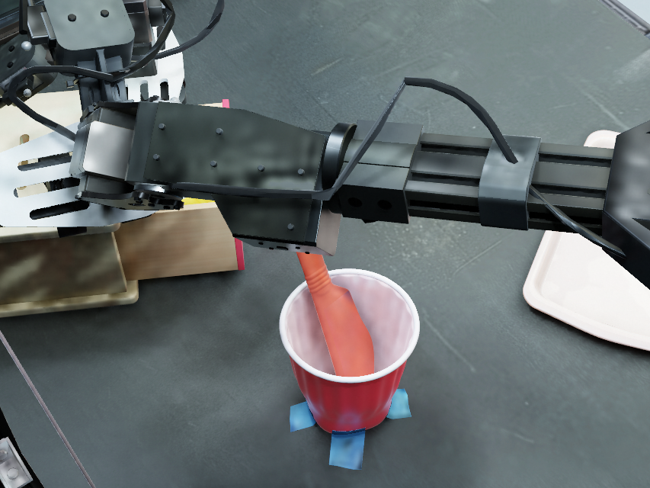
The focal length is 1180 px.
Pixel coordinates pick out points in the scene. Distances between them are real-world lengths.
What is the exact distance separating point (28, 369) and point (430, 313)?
1.088 feet

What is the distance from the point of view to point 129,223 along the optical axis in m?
0.941

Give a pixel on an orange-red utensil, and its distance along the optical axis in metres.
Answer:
(332, 303), 0.880 metres

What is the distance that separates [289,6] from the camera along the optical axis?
122.6 cm

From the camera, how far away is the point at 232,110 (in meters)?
0.607

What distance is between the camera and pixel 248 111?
0.605m

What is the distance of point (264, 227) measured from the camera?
0.592m

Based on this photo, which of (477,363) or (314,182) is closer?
(314,182)

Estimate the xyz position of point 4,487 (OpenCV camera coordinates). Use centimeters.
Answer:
(-23.4, 17.8, 87.0)

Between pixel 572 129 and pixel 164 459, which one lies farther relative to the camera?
pixel 572 129

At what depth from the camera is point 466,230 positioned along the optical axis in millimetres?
1041

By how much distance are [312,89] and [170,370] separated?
1.106 ft

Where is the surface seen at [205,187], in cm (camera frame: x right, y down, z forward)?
(-6.0, -2.8, 59.6)

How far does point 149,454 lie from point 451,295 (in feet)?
0.927

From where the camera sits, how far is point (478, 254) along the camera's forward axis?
3.363 ft

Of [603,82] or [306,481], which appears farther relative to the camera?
[603,82]

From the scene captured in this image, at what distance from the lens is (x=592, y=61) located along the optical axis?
116.9 centimetres

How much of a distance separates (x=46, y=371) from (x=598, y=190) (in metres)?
0.553
